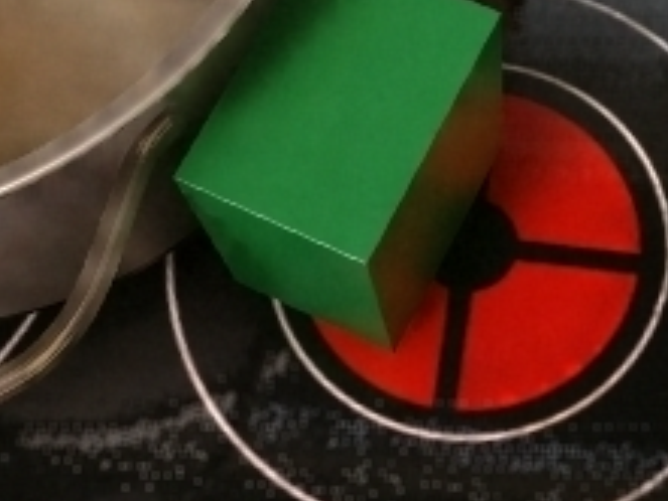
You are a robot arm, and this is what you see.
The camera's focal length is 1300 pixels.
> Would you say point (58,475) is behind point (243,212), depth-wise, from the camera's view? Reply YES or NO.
YES
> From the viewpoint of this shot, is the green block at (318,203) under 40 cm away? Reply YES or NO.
YES
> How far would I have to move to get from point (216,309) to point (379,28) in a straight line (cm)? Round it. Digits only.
5
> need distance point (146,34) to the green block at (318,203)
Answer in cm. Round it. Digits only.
7
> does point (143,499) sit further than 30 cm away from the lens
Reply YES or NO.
NO
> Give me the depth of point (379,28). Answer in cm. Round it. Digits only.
17
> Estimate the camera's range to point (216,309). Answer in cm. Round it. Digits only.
20
